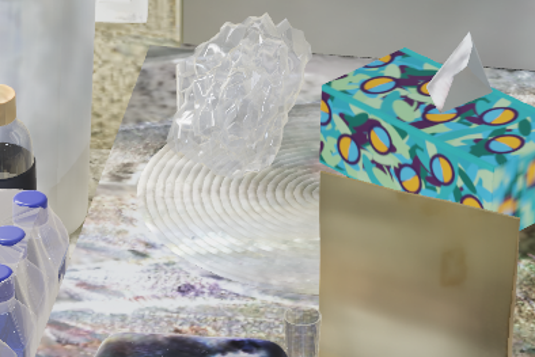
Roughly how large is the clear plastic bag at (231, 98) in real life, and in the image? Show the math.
Physical size ~ 15.8 cm
Edge pixels: (206, 166), (262, 15)
Apparent size = sqrt((262 - 206)**2 + (166 - 15)**2) = 161 px
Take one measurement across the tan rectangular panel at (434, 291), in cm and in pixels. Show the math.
Physical size ~ 17.1 cm
Edge pixels: (319, 265), (514, 310)
Apparent size = sqrt((514 - 319)**2 + (310 - 265)**2) = 200 px
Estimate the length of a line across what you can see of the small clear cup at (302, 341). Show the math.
Physical size ~ 2.8 cm
Edge pixels: (285, 341), (319, 341)
Apparent size = 319 - 285 = 34 px
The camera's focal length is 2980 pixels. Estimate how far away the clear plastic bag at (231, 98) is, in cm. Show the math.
Depth = focal length * physical size / apparent size = 2980 * 15.8 / 161 = 292.4 cm
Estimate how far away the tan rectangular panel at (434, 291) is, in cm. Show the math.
Depth = focal length * physical size / apparent size = 2980 * 17.1 / 200 = 254.8 cm
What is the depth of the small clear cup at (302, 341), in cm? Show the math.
Depth = focal length * physical size / apparent size = 2980 * 2.8 / 34 = 245.4 cm
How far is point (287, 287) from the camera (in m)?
2.63
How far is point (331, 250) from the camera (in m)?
2.47
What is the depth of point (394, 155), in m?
2.75
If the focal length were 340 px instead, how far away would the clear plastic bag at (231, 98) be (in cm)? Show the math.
Depth = focal length * physical size / apparent size = 340 * 15.8 / 161 = 33.4 cm
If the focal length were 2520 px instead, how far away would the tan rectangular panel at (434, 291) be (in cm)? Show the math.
Depth = focal length * physical size / apparent size = 2520 * 17.1 / 200 = 215.5 cm
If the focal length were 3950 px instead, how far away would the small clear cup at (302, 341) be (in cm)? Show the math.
Depth = focal length * physical size / apparent size = 3950 * 2.8 / 34 = 325.3 cm
